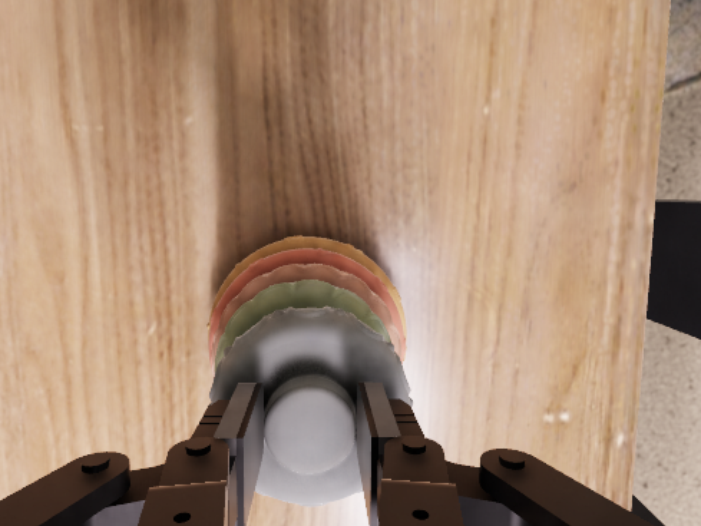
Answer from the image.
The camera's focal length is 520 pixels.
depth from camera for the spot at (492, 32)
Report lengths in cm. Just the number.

24.5

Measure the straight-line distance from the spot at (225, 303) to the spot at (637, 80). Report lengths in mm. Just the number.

218

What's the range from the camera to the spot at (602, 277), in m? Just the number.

0.264

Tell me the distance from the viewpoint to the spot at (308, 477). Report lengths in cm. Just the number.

15.6

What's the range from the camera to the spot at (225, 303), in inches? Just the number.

8.7

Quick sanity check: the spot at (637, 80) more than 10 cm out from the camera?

Yes.

